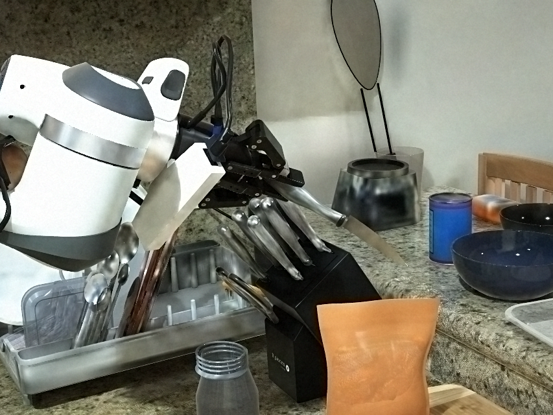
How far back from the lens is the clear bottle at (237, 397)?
The camera is 87.2 cm from the clear bottle at (237, 397).
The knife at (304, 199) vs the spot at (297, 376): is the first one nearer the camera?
Yes
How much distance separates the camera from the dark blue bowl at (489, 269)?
Maybe 120.3 cm.
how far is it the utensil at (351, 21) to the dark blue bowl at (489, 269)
Approximately 76.7 cm.
